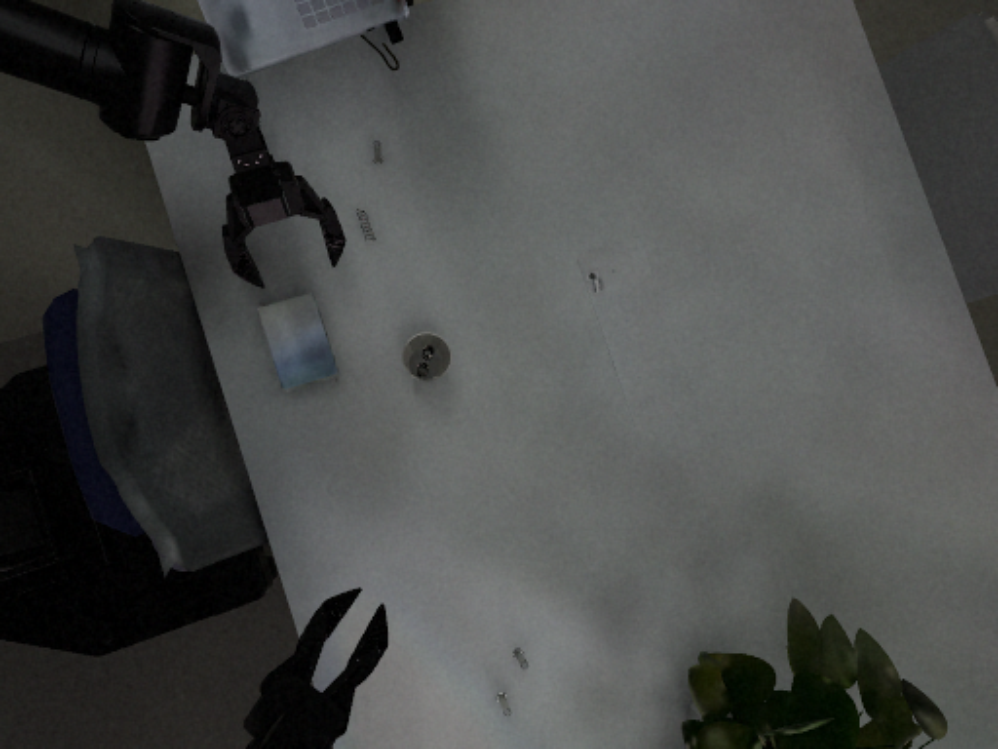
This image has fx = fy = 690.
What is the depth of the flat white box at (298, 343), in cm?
98.3
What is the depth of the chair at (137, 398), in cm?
83.1
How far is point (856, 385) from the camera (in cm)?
112.9
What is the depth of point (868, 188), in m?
1.169
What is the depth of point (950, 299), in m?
1.169
